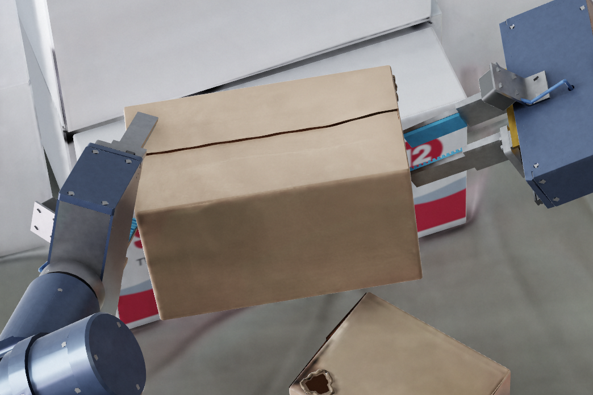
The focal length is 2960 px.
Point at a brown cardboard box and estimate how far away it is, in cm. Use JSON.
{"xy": [228, 226], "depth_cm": 227.0}
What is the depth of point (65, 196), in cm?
212.5
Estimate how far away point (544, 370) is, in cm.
259.5
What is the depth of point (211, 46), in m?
2.507
